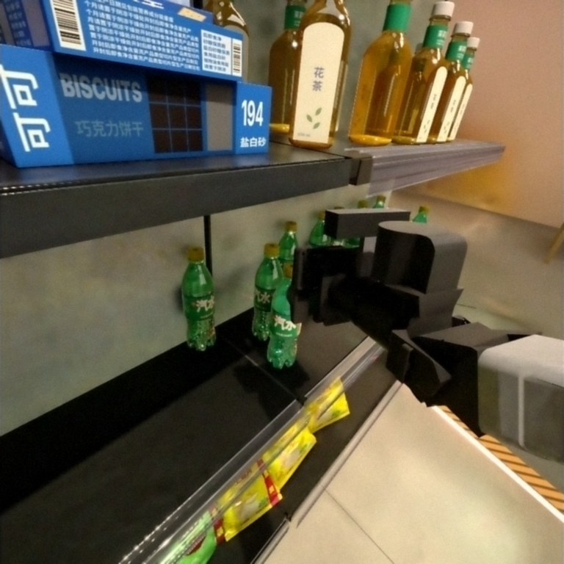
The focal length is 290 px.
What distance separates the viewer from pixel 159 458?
1.452 feet

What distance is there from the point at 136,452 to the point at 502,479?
1307 millimetres

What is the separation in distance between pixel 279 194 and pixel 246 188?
4.0 cm

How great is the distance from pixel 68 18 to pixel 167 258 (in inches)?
16.17

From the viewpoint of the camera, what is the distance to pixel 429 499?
3.303 ft

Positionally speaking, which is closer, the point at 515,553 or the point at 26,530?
the point at 26,530

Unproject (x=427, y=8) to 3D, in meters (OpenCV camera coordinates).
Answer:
(0.404, -0.758, 0.814)

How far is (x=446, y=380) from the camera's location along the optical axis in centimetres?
19.8

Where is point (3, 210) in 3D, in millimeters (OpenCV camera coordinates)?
(-123, -32, 129)

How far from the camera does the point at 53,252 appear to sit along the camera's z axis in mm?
402

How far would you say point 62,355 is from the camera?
1.538 ft

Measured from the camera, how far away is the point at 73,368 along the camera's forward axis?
49.1cm

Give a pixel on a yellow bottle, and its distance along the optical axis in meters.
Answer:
[314,87], 0.329 meters

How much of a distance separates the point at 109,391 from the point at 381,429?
42.37 inches

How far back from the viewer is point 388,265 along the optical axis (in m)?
0.250

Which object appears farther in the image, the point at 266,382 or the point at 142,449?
the point at 266,382

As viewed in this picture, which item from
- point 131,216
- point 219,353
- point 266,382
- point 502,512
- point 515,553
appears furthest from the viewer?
point 502,512

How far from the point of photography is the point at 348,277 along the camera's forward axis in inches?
12.96
